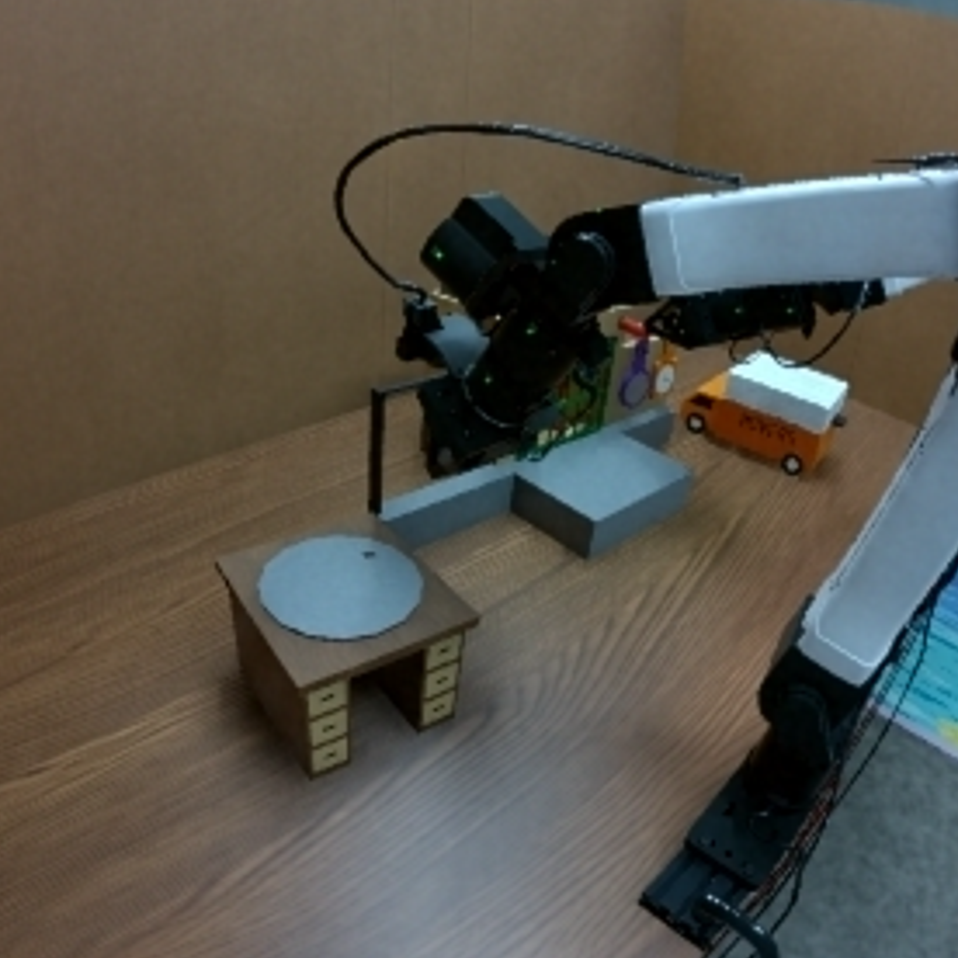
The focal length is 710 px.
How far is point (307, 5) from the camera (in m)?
0.737
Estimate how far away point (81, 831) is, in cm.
43.3
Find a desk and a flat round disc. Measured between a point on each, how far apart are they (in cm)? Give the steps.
Desk: at (317, 695), depth: about 45.6 cm
Flat round disc: at (303, 602), depth: about 49.8 cm
Gap across the image: about 5.8 cm
Depth gap = 49.8 - 45.6 = 4.2 cm
Distance = sqrt(gap across the image^2 + depth gap^2) = sqrt(5.8^2 + 4.2^2) = 7.2 cm
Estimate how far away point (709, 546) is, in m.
0.792
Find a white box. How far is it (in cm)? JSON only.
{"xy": [803, 411], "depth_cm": 91.4}
